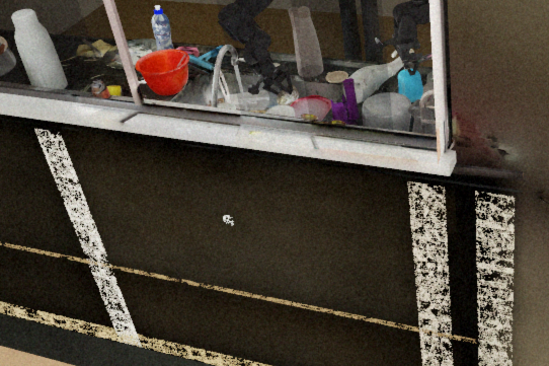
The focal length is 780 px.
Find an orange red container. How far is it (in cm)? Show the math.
Location: (157, 64)
Opposite edges: (140, 72), (188, 72)
Span in the image = 188 − 140 = 48 px
Physical span ≈ 15.6 cm
Distance from the camera = focal length × physical span ÷ span in the image = 780 × 15.6 ÷ 48 = 253.5 cm
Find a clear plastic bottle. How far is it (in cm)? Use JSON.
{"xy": [163, 20], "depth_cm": 274.1}
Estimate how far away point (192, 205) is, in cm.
258.3
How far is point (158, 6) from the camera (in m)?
2.73
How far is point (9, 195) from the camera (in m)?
2.91
